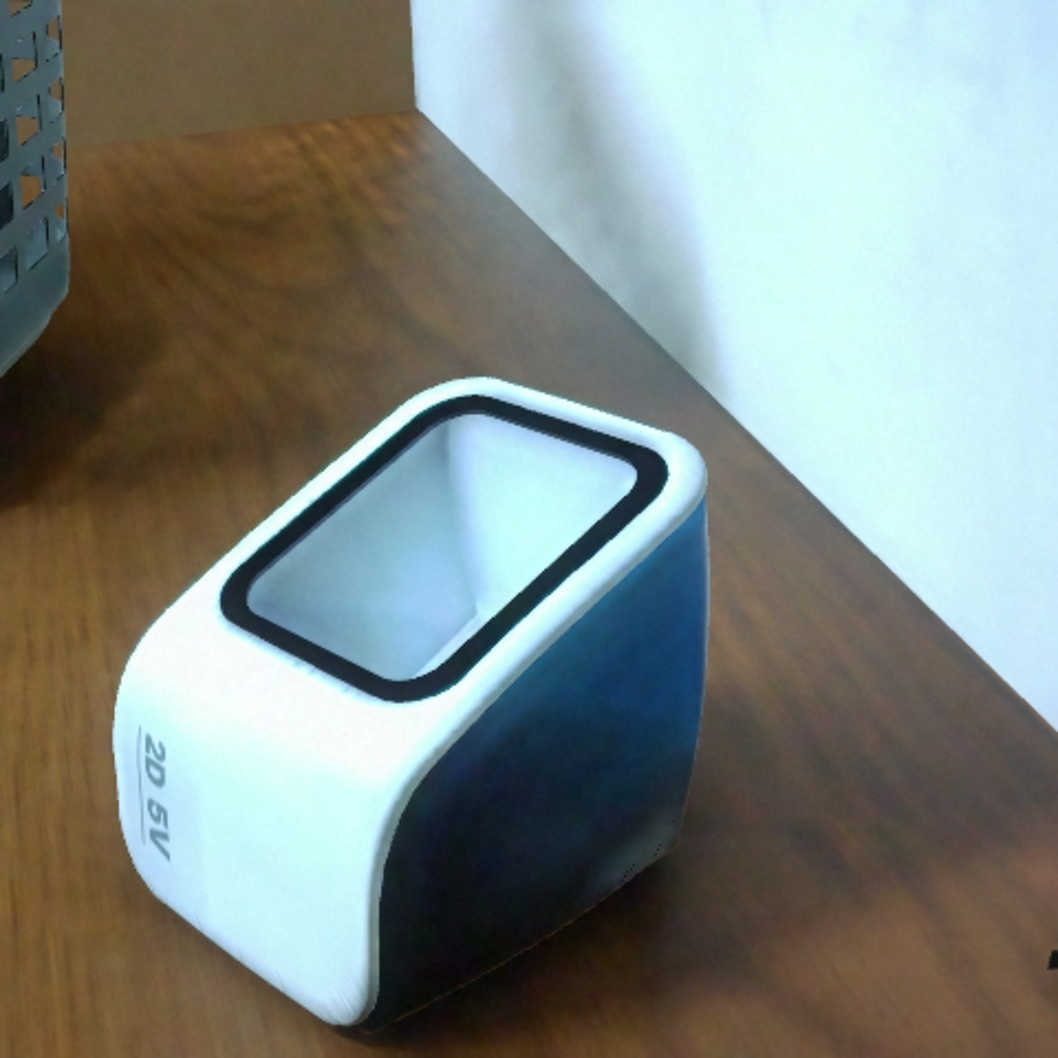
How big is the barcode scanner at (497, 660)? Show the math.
Real size ≈ 13.8 cm
Edges: (187, 919), (705, 488)
Size in pixels = √((705 - 187)² + (919 - 488)²) = 674 px
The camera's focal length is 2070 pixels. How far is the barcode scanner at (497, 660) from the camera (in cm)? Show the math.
Distance from the camera = focal length × real size / size in pixels = 2070 × 13.8 / 674 = 42.4 cm
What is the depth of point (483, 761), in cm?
39.1
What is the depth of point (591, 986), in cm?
41.1
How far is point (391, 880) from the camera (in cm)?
38.4
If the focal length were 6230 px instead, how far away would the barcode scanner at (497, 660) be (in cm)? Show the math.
Distance from the camera = focal length × real size / size in pixels = 6230 × 13.8 / 674 = 127.6 cm
